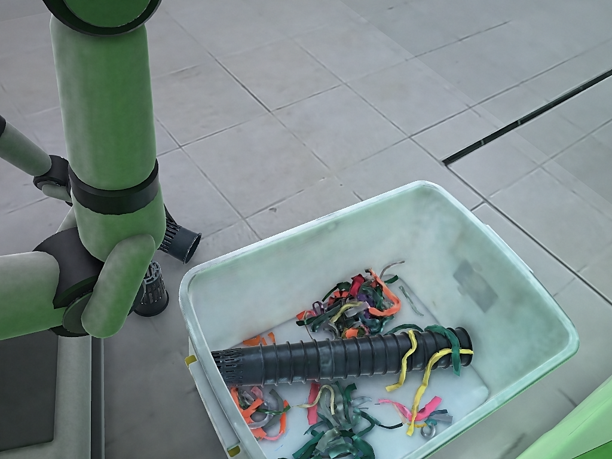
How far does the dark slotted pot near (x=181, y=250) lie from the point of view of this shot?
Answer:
About 1.07 metres
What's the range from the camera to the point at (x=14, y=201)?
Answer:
About 1.19 metres
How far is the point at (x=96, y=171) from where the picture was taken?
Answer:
About 0.34 metres
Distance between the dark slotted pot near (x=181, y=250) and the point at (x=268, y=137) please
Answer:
About 0.51 metres
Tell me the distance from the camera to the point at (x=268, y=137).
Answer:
About 1.45 metres
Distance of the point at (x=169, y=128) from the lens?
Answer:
About 1.42 metres
